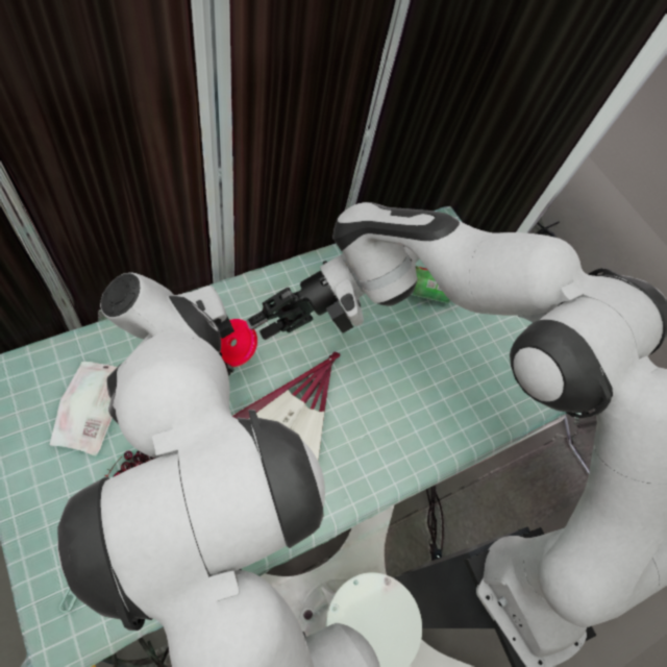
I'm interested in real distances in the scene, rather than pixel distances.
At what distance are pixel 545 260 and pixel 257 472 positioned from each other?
422 millimetres

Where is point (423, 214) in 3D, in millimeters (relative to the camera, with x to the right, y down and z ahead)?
(132, -175, 820)

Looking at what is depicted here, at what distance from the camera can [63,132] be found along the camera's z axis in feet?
3.37

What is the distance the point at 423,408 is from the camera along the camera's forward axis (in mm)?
1207

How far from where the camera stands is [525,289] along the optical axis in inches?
26.24

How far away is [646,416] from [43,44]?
0.99 metres

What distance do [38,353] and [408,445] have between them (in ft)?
2.57

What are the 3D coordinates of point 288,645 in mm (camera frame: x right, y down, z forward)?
(-36, 248, 444)

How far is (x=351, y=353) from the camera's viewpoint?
1.24 meters

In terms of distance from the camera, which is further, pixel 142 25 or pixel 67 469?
pixel 67 469

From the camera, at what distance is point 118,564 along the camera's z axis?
1.363ft

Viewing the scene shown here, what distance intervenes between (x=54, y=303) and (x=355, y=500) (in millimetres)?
1034

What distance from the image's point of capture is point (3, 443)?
41.41 inches

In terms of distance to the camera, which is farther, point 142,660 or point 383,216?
point 142,660

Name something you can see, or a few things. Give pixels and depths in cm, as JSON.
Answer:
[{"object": "folding hand fan", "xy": [286, 401], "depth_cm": 115.0}]

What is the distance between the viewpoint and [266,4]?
36.24 inches

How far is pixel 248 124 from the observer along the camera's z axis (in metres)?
1.11

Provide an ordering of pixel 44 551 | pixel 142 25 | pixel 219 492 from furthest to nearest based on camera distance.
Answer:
1. pixel 44 551
2. pixel 142 25
3. pixel 219 492
